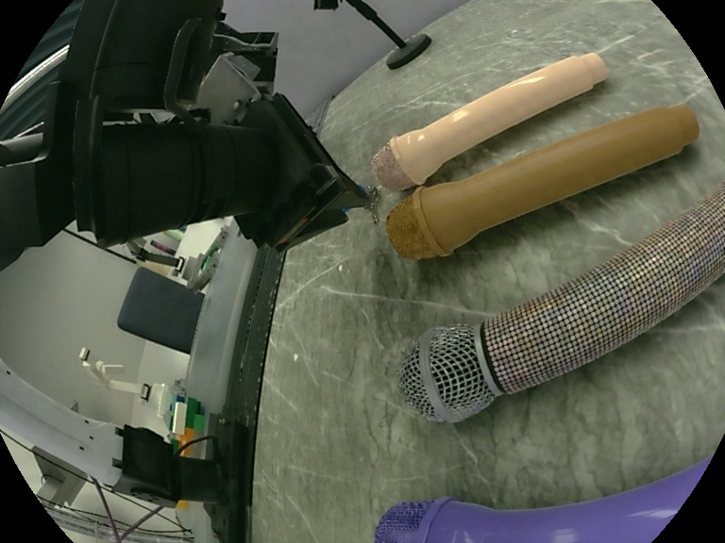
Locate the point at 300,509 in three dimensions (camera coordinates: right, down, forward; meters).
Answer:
(-0.057, 0.220, 0.180)

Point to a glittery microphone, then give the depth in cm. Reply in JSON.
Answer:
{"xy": [464, 370], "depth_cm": 10.6}

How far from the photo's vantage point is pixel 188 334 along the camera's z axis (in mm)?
1244

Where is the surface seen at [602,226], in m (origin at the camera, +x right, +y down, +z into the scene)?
(0.139, -0.026, 0.113)

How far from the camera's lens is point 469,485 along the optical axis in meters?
0.111

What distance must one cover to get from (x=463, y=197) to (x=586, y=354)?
4.26 inches

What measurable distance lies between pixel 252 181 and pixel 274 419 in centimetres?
25.1

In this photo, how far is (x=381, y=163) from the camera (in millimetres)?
224

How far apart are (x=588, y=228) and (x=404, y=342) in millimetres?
144

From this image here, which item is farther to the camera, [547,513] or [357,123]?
[357,123]

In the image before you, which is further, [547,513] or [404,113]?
[404,113]

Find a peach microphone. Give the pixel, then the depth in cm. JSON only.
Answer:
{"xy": [508, 103], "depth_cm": 16.0}

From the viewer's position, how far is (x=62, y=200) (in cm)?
6.6

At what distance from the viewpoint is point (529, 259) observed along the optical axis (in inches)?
5.69

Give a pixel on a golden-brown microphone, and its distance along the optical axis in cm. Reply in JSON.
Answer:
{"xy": [612, 147], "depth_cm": 9.2}

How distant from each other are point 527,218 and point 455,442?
146 millimetres

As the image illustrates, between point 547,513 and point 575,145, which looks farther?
point 575,145

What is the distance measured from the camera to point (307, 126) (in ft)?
0.595

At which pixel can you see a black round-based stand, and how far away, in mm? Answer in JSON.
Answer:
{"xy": [406, 51], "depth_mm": 393}

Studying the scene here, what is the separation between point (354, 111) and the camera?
46.9 centimetres

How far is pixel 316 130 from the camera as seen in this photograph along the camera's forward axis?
599mm
